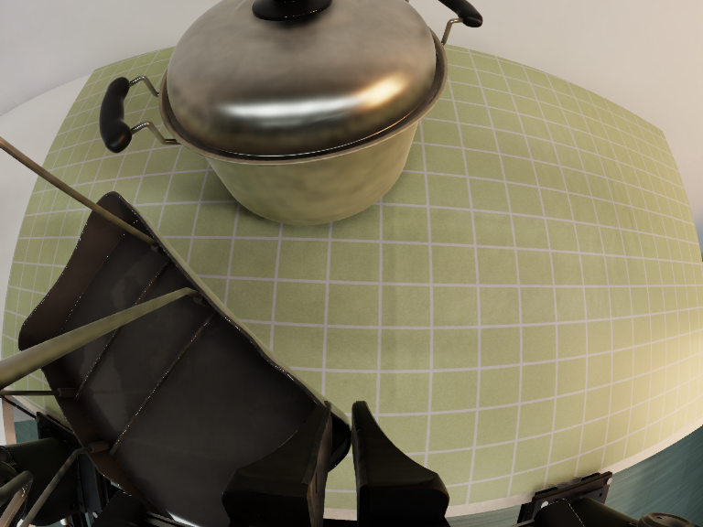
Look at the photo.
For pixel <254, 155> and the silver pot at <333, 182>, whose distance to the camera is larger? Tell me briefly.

The silver pot at <333, 182>, by depth.

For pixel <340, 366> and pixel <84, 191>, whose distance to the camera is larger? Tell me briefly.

Pixel <84, 191>, by depth.

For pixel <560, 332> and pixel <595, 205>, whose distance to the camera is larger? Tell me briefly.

Pixel <595, 205>, by depth.

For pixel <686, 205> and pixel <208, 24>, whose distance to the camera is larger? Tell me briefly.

Pixel <686, 205>, by depth.

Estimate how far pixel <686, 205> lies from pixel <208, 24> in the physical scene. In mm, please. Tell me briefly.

Best guess: 771 mm.

